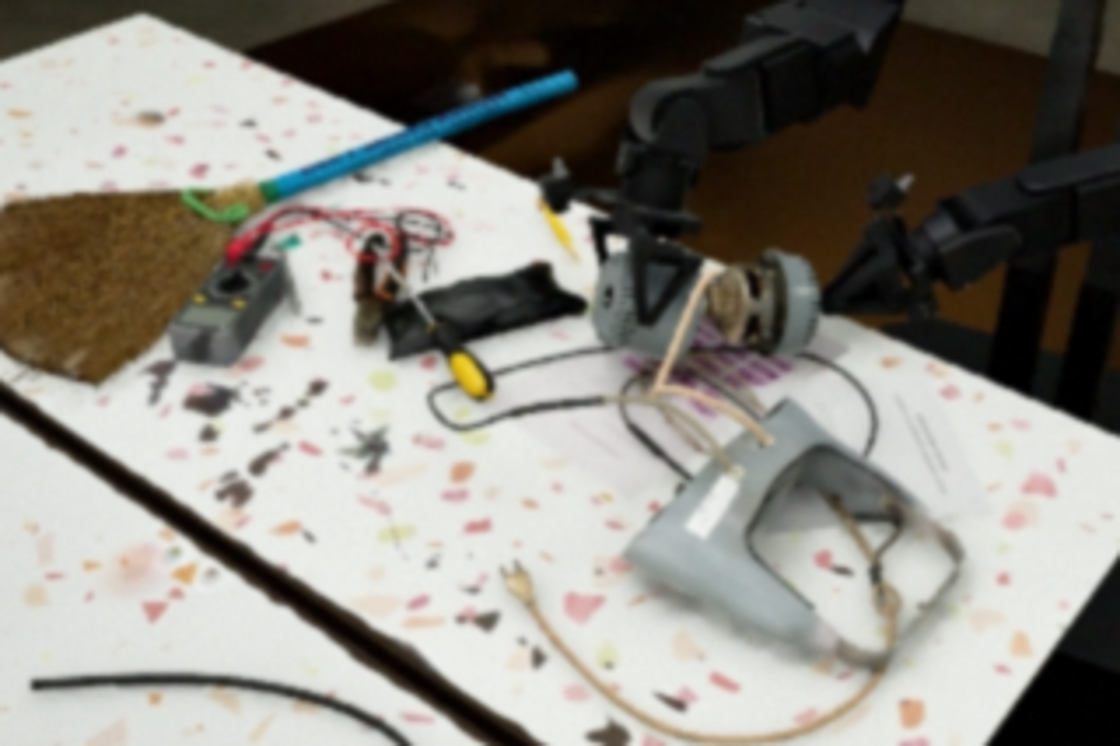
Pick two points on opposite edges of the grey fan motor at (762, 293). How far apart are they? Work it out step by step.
Actual size: about 9.7 cm
Endpoints: (755, 350), (769, 248)
Apparent size = sqrt((769 - 755)^2 + (350 - 248)^2) = 103 px
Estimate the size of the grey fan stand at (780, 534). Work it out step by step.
Actual size: about 20.4 cm
Endpoints: (699, 472), (913, 637)
Apparent size = sqrt((913 - 699)^2 + (637 - 472)^2) = 270 px
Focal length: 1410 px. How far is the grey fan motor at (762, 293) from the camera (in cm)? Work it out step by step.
Distance = focal length * actual size / apparent size = 1410 * 9.7 / 103 = 132.8 cm
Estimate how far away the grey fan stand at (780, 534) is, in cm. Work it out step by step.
Distance = focal length * actual size / apparent size = 1410 * 20.4 / 270 = 106.5 cm
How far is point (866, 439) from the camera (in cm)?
127.6
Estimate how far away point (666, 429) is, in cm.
127.4
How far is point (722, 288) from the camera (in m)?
1.314
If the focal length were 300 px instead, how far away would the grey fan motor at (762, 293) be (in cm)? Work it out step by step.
Distance = focal length * actual size / apparent size = 300 * 9.7 / 103 = 28.3 cm
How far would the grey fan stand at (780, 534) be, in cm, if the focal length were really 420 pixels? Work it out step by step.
Distance = focal length * actual size / apparent size = 420 * 20.4 / 270 = 31.7 cm
